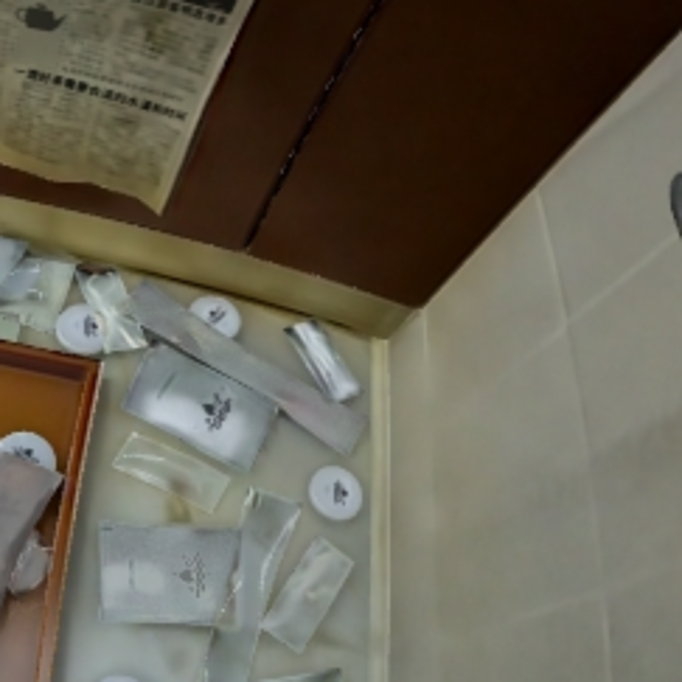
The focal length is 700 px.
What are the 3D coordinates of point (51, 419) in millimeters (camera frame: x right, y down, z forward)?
(-198, 49, 447)

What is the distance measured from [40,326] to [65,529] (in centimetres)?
16.6

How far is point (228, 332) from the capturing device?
1.777 feet

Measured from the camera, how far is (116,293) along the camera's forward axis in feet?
1.720

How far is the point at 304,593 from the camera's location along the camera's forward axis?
453 millimetres

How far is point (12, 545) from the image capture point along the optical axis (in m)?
0.372

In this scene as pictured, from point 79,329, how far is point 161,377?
0.232ft

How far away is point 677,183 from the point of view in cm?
16.7

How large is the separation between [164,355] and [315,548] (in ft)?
0.599

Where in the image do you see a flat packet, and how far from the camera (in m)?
(183, 576), 0.423 m

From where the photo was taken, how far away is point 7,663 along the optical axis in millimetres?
350

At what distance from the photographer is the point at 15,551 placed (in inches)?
14.67

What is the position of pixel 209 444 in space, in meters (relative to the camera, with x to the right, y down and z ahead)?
(-0.094, 0.073, 0.487)

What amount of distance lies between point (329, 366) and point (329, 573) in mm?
173

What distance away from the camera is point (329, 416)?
539 mm
